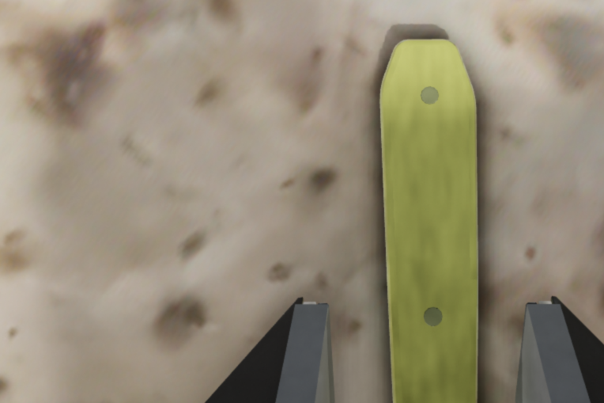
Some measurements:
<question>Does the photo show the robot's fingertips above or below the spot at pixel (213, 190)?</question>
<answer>Below.</answer>
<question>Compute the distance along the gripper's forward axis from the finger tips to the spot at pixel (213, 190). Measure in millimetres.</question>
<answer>36 mm.</answer>
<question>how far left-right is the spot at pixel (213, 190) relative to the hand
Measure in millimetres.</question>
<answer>Left: 48 mm.</answer>
